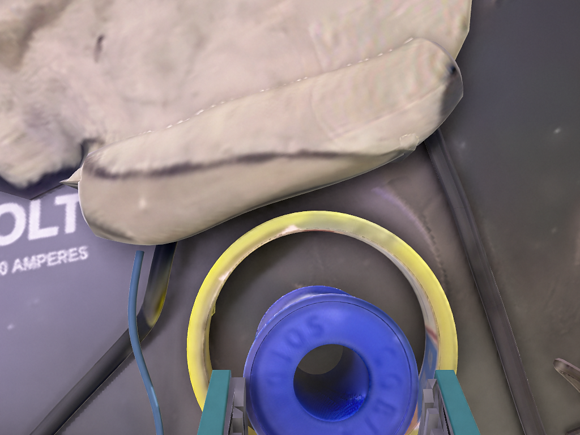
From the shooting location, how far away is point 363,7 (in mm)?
186

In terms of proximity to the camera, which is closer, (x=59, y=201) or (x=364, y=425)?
(x=364, y=425)

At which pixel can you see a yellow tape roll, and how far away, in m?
(443,349), 0.181 m

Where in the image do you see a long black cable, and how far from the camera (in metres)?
[512, 352], 0.196 metres

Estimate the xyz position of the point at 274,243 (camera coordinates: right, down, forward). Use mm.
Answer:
(-6, 9, 204)

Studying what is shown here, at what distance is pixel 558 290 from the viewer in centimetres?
20.2

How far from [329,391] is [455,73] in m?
0.106

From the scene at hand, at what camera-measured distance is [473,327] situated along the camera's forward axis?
7.93 inches

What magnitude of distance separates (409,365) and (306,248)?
3.20 inches

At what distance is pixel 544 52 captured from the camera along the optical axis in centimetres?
20.8

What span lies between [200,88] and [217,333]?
8.5 cm

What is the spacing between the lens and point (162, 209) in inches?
6.77

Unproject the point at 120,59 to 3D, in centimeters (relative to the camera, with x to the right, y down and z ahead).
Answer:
(-5.4, -5.0, 18.1)

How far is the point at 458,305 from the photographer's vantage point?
20.2cm

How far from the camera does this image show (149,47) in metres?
0.181

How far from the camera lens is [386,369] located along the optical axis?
0.129m

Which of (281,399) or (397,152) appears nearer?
(281,399)

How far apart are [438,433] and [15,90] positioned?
0.570 ft

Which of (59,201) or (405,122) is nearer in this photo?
(405,122)
